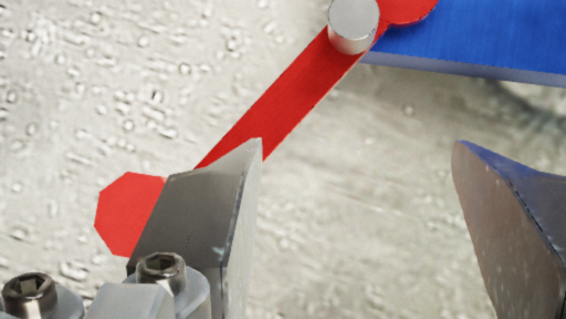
- Looking at the image, how far left or right of the fingertips is the spot at pixel (385, 41)?
- Right by 0.017 m.
- Please give the horizontal and the vertical move that line up the jaws with the spot at pixel (125, 211).
- Left by 0.057 m and down by 0.028 m.
- Lateral offset, tool tip to the spot at pixel (453, 60)?
- Right by 0.040 m.
- I need the approach-axis distance from the fingertips to the spot at pixel (385, 41).
- 0.103 m.
- Estimate the distance between the camera and the spot at pixel (453, 60).
- 0.228 m.
- The spot at pixel (125, 211): still ahead of the fingertips after they advance 0.01 m in the direction they face?
- Yep.
